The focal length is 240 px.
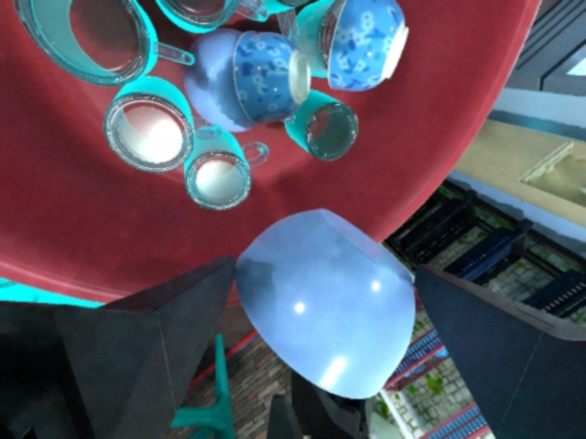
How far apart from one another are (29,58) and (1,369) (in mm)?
254

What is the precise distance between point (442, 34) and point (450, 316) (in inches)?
9.94

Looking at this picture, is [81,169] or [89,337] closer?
[89,337]

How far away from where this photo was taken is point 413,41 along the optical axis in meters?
0.234

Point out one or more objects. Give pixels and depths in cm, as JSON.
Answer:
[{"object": "black rack", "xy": [571, 285], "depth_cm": 82.7}, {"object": "small blue patterned bowl", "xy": [366, 50], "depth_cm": 19.2}, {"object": "cup", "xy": [317, 135], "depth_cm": 24.8}, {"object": "light blue bowl", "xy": [341, 325], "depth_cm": 8.3}, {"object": "clear glass mug", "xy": [107, 49], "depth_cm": 14.8}]

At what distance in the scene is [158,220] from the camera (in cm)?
24.4

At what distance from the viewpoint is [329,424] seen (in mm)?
197

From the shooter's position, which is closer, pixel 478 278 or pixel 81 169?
pixel 81 169

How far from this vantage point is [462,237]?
53.60 inches

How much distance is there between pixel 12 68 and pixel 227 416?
164.6 centimetres

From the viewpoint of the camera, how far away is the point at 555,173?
38.67 inches

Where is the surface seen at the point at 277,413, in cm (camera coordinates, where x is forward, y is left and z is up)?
(16.2, 1.1, -13.3)

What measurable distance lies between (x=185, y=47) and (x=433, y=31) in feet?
0.763

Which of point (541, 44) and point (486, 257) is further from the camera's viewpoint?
point (541, 44)

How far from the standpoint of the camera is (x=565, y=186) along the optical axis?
3.081 ft

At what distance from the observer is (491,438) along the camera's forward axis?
3.081 ft

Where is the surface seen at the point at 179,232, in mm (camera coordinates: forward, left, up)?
(251, 121, -14)

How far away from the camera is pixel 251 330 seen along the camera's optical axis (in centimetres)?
180.6
